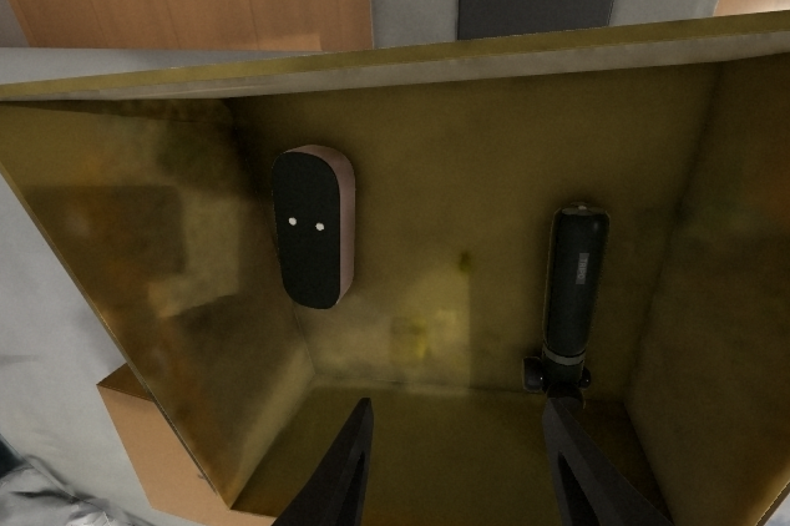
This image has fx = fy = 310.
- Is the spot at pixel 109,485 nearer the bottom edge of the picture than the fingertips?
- yep
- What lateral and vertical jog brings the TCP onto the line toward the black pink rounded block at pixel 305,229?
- left: 0.091 m / up: 0.014 m
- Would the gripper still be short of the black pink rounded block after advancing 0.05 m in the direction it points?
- yep
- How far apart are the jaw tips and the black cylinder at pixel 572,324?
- roughly 0.112 m
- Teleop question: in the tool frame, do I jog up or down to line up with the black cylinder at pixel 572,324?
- down
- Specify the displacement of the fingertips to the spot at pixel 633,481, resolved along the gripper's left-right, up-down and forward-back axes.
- right: 0.120 m / down: 0.128 m / forward: 0.028 m
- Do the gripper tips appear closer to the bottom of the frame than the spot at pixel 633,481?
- nope
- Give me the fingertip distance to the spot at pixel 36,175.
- roughly 0.175 m
